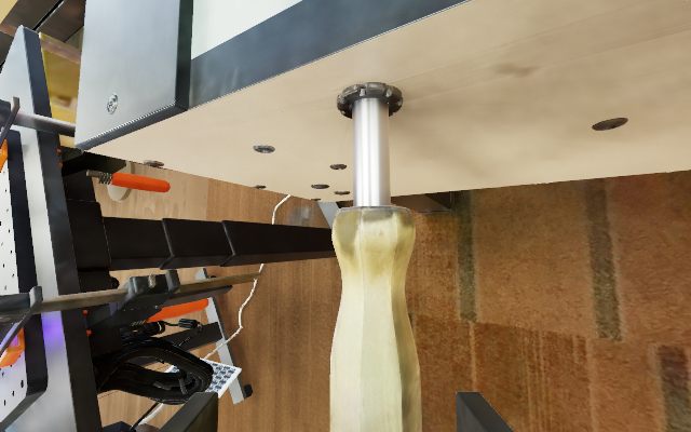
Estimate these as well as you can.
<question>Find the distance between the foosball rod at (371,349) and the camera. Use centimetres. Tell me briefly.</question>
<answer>Roughly 9.9 cm from the viewpoint.</answer>
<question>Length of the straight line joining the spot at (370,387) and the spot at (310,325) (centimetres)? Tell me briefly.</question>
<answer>roughly 107.8 cm</answer>
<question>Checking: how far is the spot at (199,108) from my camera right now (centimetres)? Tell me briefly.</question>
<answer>Maybe 13.0 cm.</answer>
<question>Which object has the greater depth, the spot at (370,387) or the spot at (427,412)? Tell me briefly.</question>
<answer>I think the spot at (427,412).</answer>
